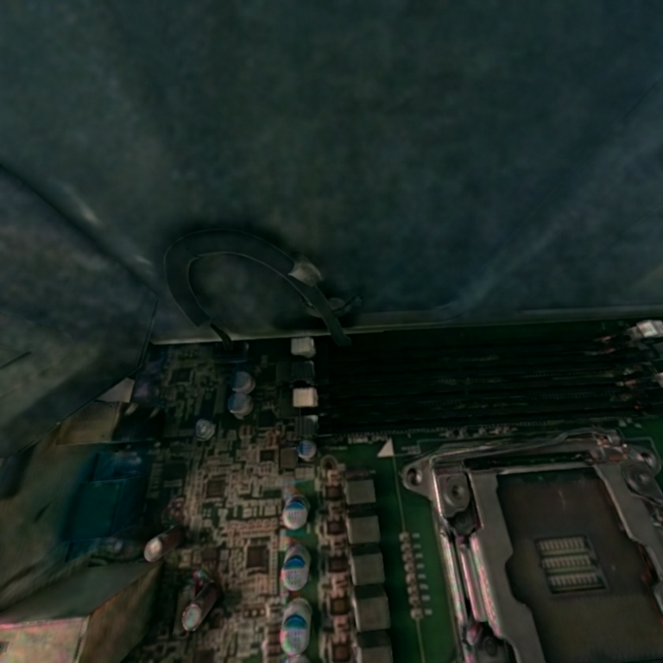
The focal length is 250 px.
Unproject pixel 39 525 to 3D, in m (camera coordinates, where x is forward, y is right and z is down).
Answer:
(0.069, -0.083, 0.055)

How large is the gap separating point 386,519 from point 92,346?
10.6 centimetres

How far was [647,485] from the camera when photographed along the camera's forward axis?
0.089 m

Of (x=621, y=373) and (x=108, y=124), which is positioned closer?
(x=108, y=124)

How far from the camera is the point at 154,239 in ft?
0.202

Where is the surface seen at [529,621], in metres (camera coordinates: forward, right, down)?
(0.072, 0.058, 0.086)

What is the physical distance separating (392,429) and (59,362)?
10.1 cm

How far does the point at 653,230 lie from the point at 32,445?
0.612 feet

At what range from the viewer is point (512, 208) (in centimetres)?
6.5

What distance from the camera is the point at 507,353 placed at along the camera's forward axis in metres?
0.116

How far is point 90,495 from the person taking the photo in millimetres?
80

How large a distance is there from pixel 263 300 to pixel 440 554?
0.362 feet

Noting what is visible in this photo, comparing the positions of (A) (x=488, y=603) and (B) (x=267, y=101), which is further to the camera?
(A) (x=488, y=603)

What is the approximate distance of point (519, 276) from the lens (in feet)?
0.289

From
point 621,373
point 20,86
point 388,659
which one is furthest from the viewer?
point 621,373

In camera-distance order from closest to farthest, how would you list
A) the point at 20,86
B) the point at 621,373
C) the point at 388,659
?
the point at 20,86 < the point at 388,659 < the point at 621,373

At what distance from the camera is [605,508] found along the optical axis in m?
0.089

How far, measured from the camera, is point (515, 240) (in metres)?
0.076

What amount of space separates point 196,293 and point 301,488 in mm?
81

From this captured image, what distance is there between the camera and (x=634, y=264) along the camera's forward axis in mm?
87

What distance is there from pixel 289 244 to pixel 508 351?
0.109m

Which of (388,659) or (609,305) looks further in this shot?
(609,305)

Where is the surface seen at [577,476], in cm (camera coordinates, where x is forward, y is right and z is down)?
(9.3, 9.3, 5.5)
